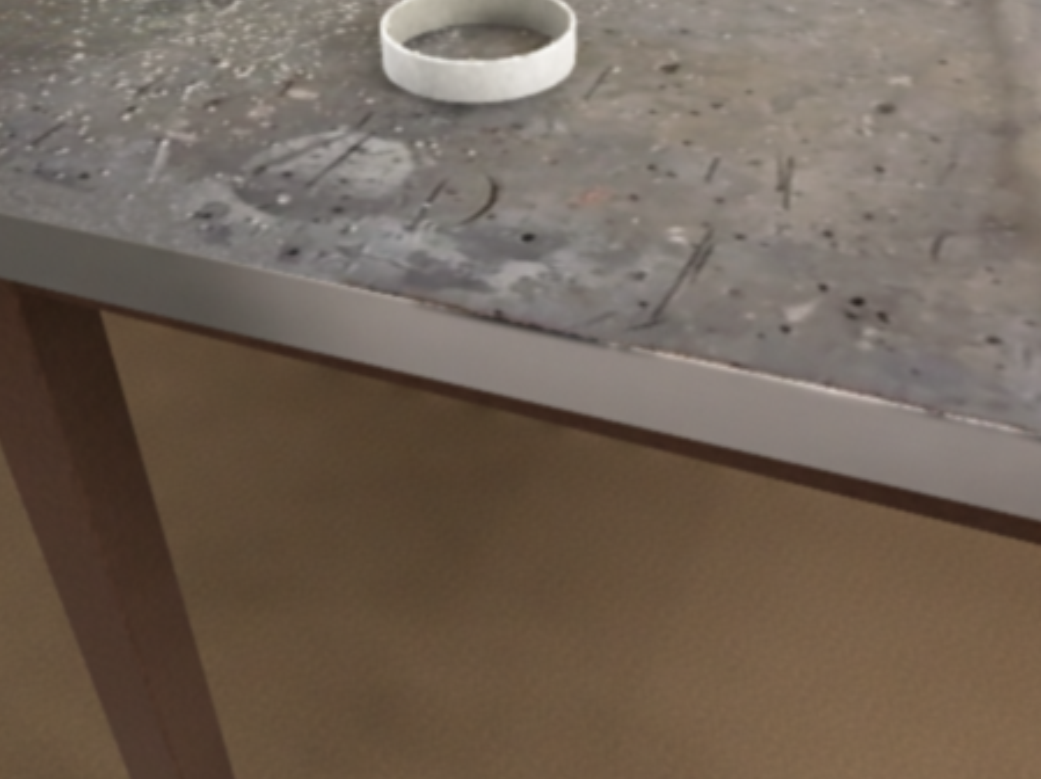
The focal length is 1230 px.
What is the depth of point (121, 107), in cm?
46.0
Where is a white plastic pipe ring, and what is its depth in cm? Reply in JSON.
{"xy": [536, 68], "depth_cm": 45.3}
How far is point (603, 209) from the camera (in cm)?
39.7
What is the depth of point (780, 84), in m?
0.461
